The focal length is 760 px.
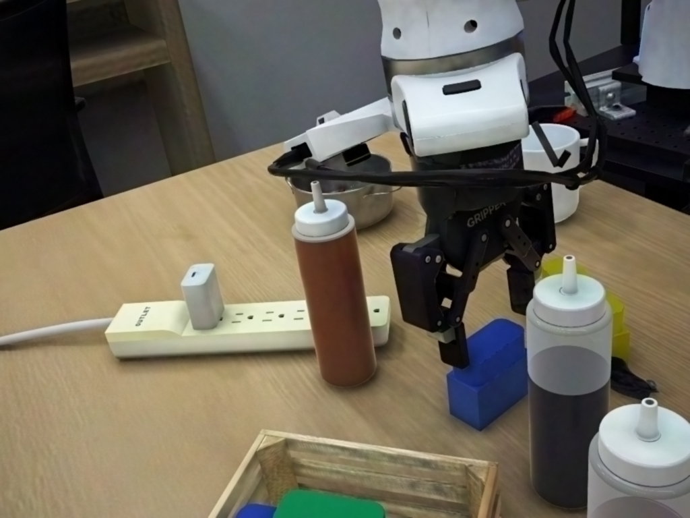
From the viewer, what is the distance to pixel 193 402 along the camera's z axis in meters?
0.644

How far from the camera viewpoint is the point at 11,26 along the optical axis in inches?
59.69

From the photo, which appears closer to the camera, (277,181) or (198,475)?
(198,475)

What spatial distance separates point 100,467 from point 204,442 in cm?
8.1

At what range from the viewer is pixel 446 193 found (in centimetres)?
48.7

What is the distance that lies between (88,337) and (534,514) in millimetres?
466

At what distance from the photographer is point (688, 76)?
951 mm

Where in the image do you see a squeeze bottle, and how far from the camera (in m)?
(343, 289), 0.584 m

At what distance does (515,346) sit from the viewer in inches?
22.25

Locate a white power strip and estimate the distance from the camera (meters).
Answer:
[133, 326], 0.696 meters

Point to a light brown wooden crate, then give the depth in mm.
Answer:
(478, 496), 457 mm

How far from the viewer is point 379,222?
0.884 metres

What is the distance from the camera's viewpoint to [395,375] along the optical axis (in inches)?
25.12

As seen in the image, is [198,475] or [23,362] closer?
[198,475]

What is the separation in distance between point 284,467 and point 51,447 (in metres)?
0.225

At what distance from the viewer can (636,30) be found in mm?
1341

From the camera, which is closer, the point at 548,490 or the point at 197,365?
the point at 548,490

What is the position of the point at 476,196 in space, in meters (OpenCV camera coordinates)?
(0.083, -0.039, 0.482)

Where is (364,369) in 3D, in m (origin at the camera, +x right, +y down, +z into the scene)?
(0.016, 0.090, 0.626)

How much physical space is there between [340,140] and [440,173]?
0.142 m
